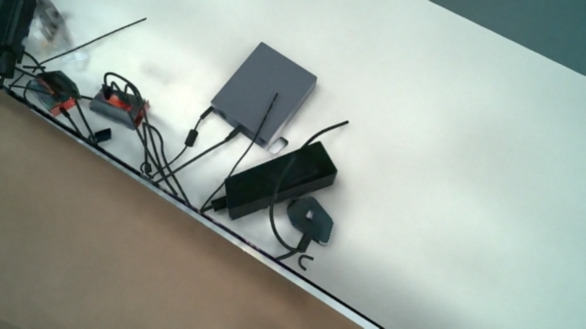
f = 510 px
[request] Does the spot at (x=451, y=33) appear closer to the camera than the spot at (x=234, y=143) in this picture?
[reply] no
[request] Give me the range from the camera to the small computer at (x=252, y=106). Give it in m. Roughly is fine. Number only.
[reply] 1.01
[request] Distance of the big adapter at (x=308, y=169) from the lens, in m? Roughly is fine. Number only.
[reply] 0.93
